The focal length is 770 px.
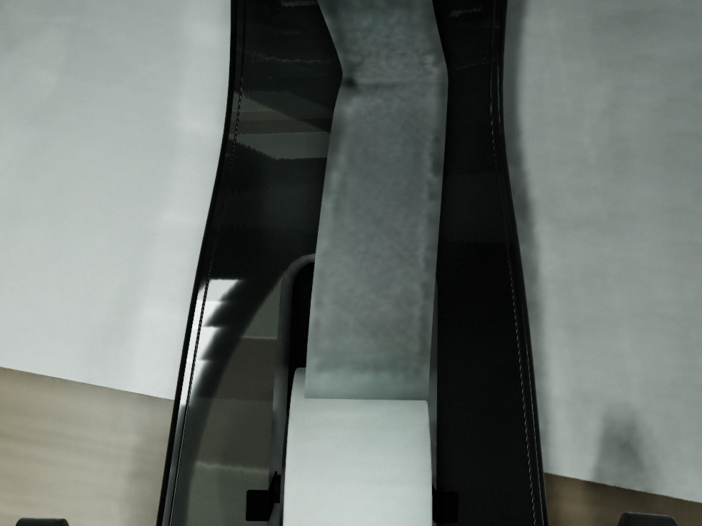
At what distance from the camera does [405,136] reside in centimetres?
12.6

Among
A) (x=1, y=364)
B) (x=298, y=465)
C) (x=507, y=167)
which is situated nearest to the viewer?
(x=298, y=465)

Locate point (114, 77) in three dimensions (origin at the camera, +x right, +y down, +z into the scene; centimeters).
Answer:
(-5.3, -4.2, 17.1)

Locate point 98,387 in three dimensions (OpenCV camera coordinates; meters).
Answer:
(-0.061, 0.030, 0.183)

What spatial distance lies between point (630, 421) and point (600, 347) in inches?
0.68

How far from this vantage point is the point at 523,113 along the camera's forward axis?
0.172 m

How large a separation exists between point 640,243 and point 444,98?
6.9cm

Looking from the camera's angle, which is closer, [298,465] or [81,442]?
[298,465]

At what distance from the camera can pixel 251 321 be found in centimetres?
11.8

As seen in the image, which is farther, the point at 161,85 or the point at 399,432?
the point at 161,85

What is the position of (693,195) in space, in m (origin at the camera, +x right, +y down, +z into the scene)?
(0.076, -0.015, 0.172)

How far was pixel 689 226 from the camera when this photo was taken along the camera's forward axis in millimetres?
172

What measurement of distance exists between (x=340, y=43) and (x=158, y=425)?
0.348ft

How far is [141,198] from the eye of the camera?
170 mm

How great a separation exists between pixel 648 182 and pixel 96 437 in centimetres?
14.0

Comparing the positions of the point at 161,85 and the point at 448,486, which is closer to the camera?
the point at 448,486

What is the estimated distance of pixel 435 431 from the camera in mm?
117

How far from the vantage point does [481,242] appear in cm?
12.3

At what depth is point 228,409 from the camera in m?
0.115

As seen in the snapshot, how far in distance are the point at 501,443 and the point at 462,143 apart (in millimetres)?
49

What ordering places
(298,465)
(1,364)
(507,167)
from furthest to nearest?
(1,364) → (507,167) → (298,465)

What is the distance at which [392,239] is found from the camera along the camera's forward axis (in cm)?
12.0
